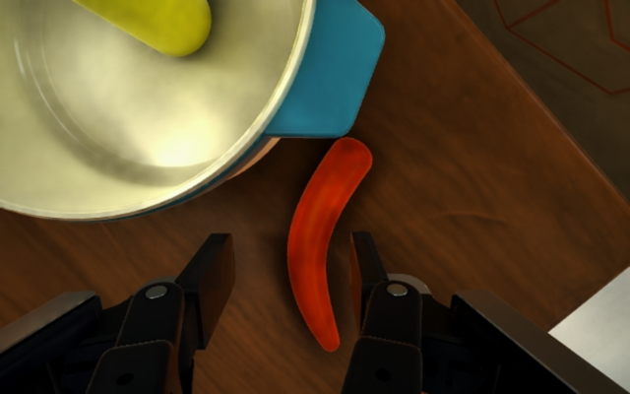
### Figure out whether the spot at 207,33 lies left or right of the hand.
left

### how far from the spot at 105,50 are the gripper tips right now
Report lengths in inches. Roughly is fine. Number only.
4

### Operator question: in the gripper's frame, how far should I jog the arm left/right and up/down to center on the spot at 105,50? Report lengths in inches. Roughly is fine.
3 left and 3 up

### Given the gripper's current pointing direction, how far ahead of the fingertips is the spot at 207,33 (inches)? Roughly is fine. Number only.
1

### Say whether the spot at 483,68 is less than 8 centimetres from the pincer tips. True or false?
false

